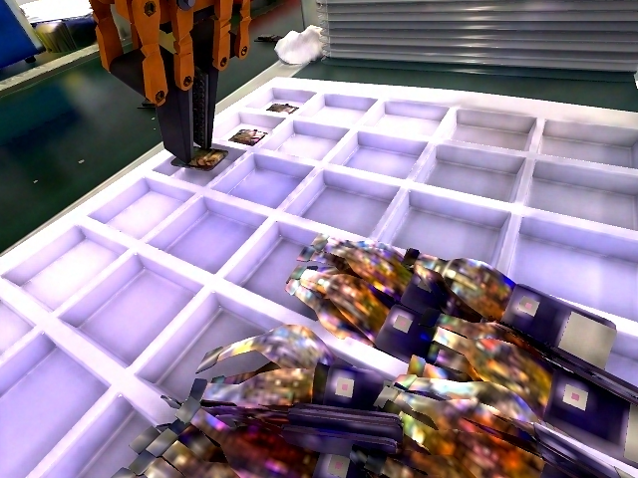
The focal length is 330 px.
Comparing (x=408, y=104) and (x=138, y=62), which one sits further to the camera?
(x=408, y=104)

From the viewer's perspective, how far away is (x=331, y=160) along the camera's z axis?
23.0 cm

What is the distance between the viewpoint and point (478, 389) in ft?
0.360

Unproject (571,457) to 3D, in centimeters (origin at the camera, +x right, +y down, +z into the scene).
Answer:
(7.2, 6.2, 9.4)

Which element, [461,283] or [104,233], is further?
[104,233]

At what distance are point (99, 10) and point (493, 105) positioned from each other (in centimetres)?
25.5

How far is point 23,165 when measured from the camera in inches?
12.78

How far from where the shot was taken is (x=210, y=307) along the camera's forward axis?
0.533 ft

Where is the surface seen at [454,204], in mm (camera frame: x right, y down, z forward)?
(77, -20, 188)

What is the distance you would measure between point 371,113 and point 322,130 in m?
0.042

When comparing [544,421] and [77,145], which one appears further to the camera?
[77,145]

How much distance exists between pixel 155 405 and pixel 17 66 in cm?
73.8

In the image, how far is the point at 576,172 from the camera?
19.5 cm

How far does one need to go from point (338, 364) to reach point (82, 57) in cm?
70.1

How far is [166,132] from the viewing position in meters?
0.220

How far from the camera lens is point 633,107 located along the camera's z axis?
0.257m

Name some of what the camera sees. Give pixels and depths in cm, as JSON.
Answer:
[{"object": "plastic tray", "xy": [623, 78], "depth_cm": 28.7}]

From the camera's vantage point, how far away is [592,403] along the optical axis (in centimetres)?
11.0
